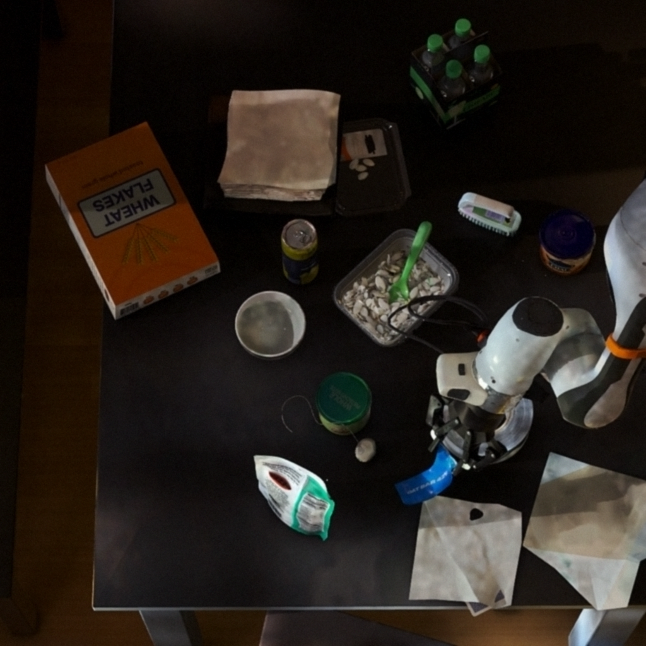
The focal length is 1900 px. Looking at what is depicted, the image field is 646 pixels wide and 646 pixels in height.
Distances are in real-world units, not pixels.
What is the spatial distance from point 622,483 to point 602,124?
0.64 metres

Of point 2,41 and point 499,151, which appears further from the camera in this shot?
point 2,41

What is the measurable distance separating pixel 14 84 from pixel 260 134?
0.67 m

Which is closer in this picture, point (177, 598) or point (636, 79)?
point (177, 598)

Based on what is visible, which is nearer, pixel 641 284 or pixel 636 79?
pixel 641 284

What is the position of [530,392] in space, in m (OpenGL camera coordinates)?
(0.304, -0.101, -2.789)

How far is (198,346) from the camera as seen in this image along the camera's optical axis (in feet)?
10.25

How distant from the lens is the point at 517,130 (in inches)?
128.41

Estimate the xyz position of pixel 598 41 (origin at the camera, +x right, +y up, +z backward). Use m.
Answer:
(0.481, 0.492, -3.324)

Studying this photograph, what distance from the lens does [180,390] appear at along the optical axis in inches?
121.89

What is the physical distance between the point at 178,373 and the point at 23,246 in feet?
1.80

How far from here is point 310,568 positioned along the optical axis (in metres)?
2.99

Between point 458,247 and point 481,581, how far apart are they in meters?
0.57

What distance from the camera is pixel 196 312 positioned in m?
3.15

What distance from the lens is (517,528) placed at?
3.00 meters

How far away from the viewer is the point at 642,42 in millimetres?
3322

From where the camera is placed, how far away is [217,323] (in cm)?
313.8
